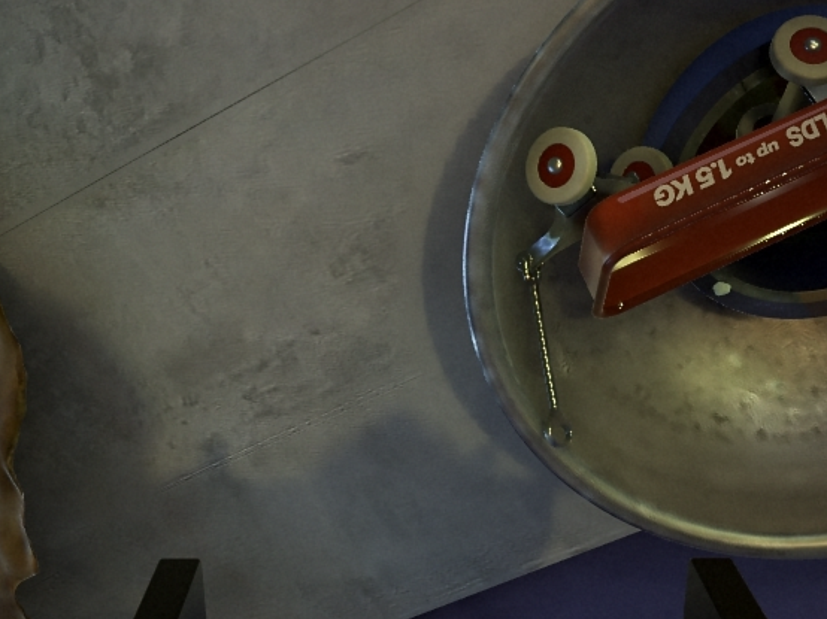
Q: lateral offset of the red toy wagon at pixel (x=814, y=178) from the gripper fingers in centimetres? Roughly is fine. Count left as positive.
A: -12
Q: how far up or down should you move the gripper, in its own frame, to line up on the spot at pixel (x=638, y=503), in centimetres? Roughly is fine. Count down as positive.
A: 4
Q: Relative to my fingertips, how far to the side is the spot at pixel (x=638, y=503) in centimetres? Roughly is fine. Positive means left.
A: -6
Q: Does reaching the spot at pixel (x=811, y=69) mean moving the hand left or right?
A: right
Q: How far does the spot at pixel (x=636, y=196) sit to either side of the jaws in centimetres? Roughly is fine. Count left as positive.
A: -5
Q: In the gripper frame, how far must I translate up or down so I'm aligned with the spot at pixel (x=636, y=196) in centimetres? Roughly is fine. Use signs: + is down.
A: -6
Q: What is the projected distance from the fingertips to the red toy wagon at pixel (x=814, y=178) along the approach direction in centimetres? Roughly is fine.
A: 14
